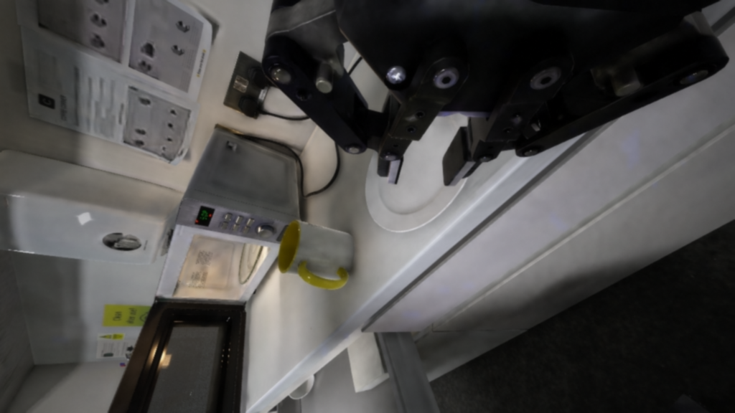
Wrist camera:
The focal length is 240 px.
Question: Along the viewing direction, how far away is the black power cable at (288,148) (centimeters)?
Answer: 72.9 centimeters.

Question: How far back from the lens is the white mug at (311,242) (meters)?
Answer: 0.344 meters.

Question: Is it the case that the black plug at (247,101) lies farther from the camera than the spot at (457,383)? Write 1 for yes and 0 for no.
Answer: 0

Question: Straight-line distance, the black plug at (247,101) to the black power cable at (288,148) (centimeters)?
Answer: 16.2 centimeters.

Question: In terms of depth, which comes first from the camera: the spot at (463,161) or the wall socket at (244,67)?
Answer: The spot at (463,161).

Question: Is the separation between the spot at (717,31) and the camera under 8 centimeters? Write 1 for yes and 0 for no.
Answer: 0

